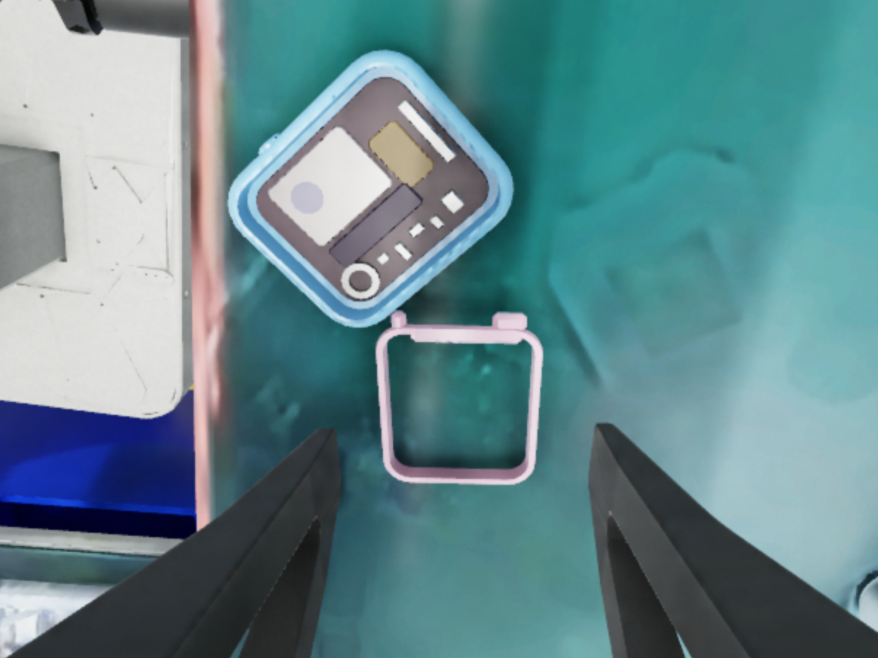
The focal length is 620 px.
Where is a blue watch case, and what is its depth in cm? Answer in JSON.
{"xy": [341, 223], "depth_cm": 11.8}
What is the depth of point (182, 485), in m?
0.765
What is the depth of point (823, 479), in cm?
14.4
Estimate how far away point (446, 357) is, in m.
0.135
